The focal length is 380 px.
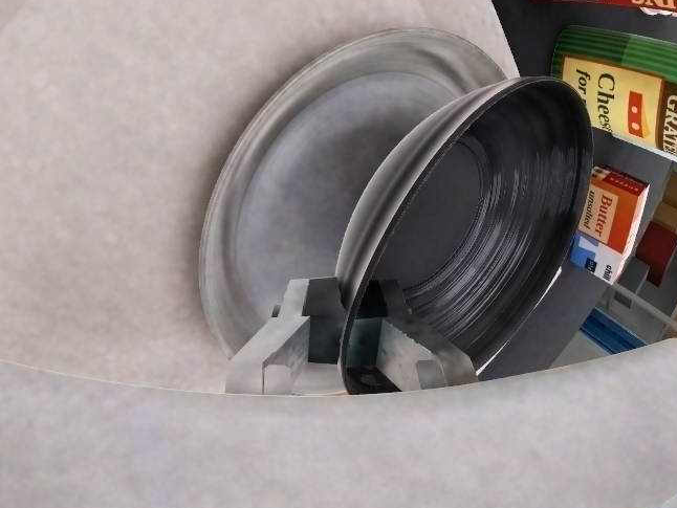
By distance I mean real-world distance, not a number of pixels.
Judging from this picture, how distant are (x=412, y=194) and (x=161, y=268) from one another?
0.090m

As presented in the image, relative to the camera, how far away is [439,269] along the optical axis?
183 millimetres

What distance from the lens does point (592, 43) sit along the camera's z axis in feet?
0.519

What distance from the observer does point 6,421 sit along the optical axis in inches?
1.79

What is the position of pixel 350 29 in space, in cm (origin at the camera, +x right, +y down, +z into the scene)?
(0.6, -7.7, 11.3)

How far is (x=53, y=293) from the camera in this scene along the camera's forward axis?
4.05 inches

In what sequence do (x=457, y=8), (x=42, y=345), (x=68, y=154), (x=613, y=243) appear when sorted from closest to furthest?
(x=68, y=154) → (x=42, y=345) → (x=457, y=8) → (x=613, y=243)

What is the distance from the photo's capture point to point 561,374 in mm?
68

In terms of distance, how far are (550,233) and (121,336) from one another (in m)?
0.202

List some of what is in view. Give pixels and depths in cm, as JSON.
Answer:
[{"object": "green yellow container", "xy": [670, 78], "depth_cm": 12.4}, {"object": "butter box", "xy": [610, 250], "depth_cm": 28.1}]

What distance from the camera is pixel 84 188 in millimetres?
94

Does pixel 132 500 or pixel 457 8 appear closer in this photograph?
pixel 132 500

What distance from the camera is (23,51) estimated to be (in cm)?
6.5

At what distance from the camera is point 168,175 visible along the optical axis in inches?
4.22

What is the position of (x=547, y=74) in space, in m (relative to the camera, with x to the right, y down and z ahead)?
(0.129, -0.104, 0.185)

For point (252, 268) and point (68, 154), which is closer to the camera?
point (68, 154)

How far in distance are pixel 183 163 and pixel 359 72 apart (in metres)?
0.068

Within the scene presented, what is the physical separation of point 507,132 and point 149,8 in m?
0.142
